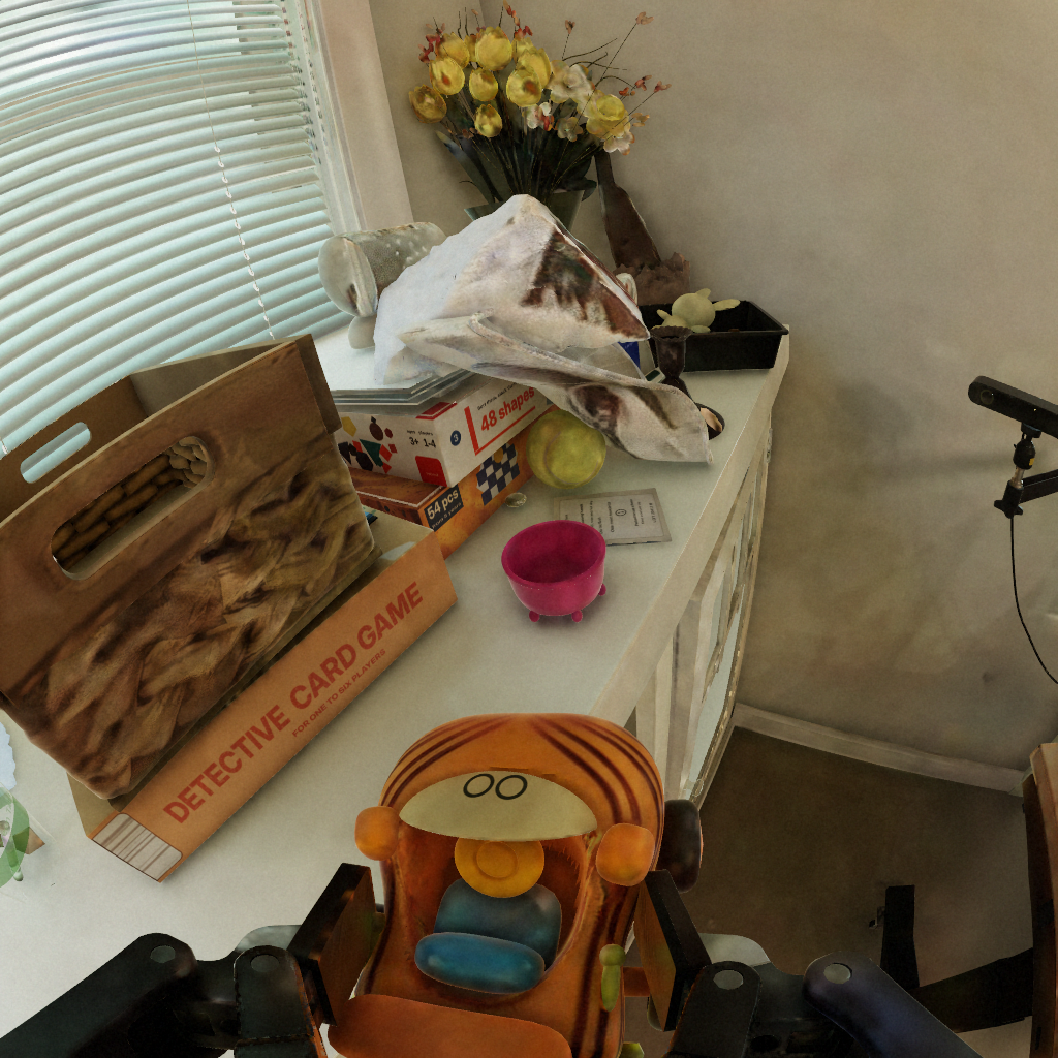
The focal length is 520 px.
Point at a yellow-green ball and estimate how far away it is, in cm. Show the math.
Position in the image: (560, 454)
Edges: (531, 430), (597, 473)
Size in pixels = sqrt((597 - 531)^2 + (473 - 430)^2) = 79 px
Physical size ≈ 5.8 cm
Distance = focal length * physical size / size in pixels = 520 * 5.8 / 79 = 38.2 cm
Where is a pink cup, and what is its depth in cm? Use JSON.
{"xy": [551, 556], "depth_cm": 31.9}
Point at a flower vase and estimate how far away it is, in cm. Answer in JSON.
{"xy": [557, 175], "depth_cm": 64.3}
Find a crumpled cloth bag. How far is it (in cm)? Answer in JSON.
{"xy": [516, 322], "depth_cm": 28.6}
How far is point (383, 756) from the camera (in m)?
0.232
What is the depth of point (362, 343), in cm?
41.5
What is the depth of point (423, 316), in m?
0.294
